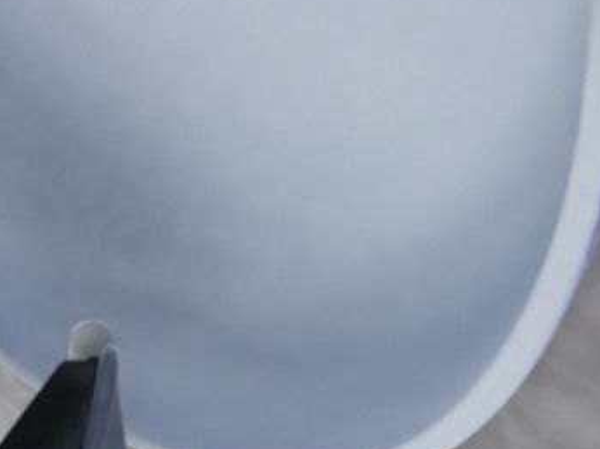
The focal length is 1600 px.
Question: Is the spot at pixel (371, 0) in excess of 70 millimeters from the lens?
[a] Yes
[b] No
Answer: a

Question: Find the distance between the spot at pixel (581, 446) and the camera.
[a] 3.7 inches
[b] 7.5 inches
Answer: b

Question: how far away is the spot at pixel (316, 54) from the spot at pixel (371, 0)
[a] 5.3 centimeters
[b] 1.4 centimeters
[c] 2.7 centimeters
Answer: b

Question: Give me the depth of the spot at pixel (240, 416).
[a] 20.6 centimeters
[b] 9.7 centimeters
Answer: a

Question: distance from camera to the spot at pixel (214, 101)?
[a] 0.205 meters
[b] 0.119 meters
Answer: a

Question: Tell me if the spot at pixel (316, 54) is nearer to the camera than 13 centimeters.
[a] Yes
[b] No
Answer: b

